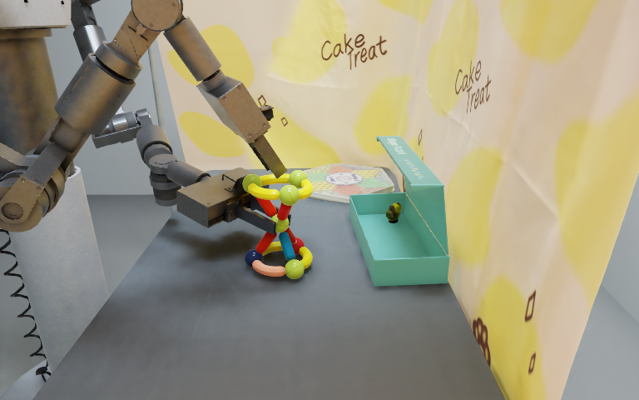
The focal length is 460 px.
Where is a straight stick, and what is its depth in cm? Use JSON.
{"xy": [285, 242], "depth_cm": 81.1}
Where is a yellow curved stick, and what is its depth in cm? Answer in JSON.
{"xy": [255, 188], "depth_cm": 76.3}
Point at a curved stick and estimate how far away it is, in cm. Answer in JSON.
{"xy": [281, 271], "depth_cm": 79.9}
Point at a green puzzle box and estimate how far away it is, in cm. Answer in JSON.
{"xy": [405, 242], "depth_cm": 93.4}
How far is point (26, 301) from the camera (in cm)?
208.2
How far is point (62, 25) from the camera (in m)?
0.893
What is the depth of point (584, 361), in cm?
165.7
